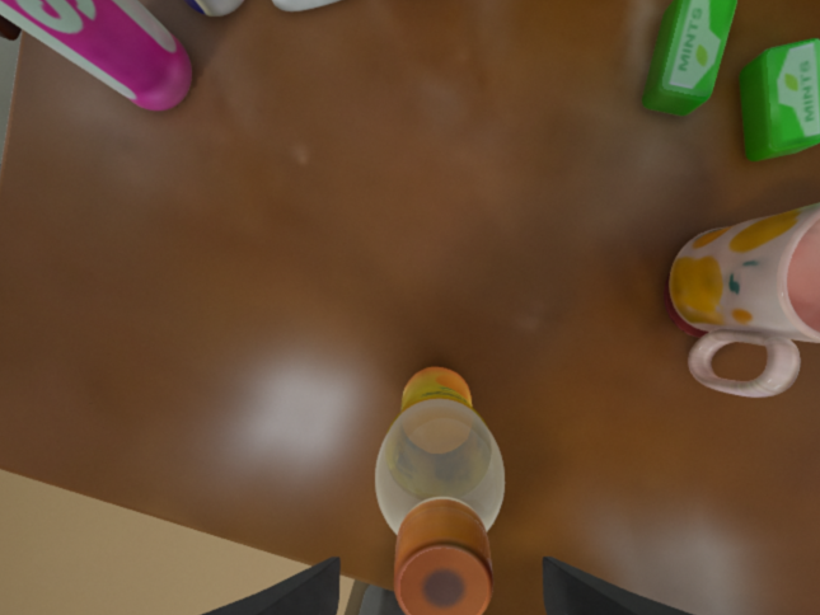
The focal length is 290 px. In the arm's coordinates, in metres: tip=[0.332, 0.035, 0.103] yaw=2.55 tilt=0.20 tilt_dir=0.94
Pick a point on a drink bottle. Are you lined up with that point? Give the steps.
Drink bottle: pixel (411, 466)
Spot straight below the gripper: (438, 412)
Gap right in the image ≈ -0.013 m
Gap up in the image ≈ 0.017 m (measured in the arm's xy plane; from this camera angle, the point appears below the landing spot)
Image right, in the arm's axes = (cos(yaw), sin(yaw)) = (cos(2.55), sin(2.55)) = (-0.830, 0.558)
Image up, in the arm's axes = (-sin(yaw), cos(yaw)) = (-0.558, -0.830)
Move = gap right · image right + gap up · image up = -0.013 · (-0.830, 0.558) + 0.017 · (-0.558, -0.830) = (0.001, -0.021) m
Goal = tip + move = (0.332, 0.035) + (0.001, -0.021) = (0.333, 0.014) m
Length of the move = √(0.001² + (-0.021)²) = 0.021 m
Lined up (within 0.02 m)? 0.021 ≥ 0.02, so no
